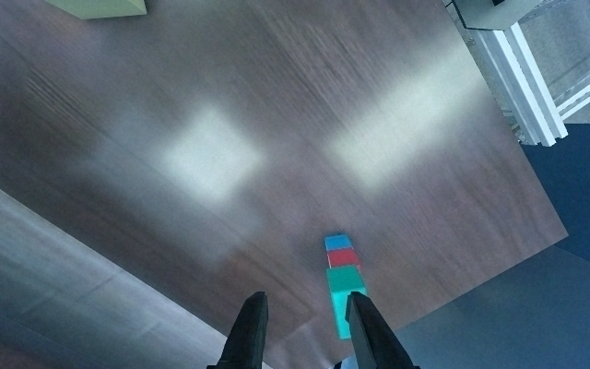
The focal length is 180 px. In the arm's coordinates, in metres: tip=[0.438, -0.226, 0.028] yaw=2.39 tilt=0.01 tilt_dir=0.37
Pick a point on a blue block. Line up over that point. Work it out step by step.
Blue block: pixel (336, 240)
Going straight down, the gripper lands at: (301, 217)
Offset right in the image ~ 0.043 m
Offset up in the image ~ -0.026 m
Image right, in the arm's axes = (cos(yaw), sin(yaw)) = (cos(2.39), sin(2.39)) = (-0.731, 0.683)
Image up, in the arm's axes = (-sin(yaw), cos(yaw)) = (-0.683, -0.731)
Move = offset right * image right + offset up * image up = 0.043 * (-0.731, 0.683) + (-0.026) * (-0.683, -0.731) = (-0.014, 0.048) m
Target = tip + move = (0.438, -0.226) + (-0.014, 0.048) = (0.424, -0.178) m
Distance to move = sqrt((-0.014)**2 + 0.048**2) = 0.050 m
Lined up to begin with (within 0.02 m)? 0.050 >= 0.02, so no
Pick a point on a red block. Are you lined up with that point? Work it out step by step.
Red block: pixel (342, 260)
Going straight down, the gripper lands at: (301, 217)
Offset right in the image ~ 0.041 m
Offset up in the image ~ -0.025 m
Image right, in the arm's axes = (cos(yaw), sin(yaw)) = (cos(2.39), sin(2.39)) = (-0.731, 0.683)
Image up, in the arm's axes = (-sin(yaw), cos(yaw)) = (-0.683, -0.731)
Move = offset right * image right + offset up * image up = 0.041 * (-0.731, 0.683) + (-0.025) * (-0.683, -0.731) = (-0.013, 0.046) m
Target = tip + move = (0.438, -0.226) + (-0.013, 0.046) = (0.425, -0.180) m
Distance to move = sqrt((-0.013)**2 + 0.046**2) = 0.048 m
Lined up (within 0.02 m)? 0.048 >= 0.02, so no
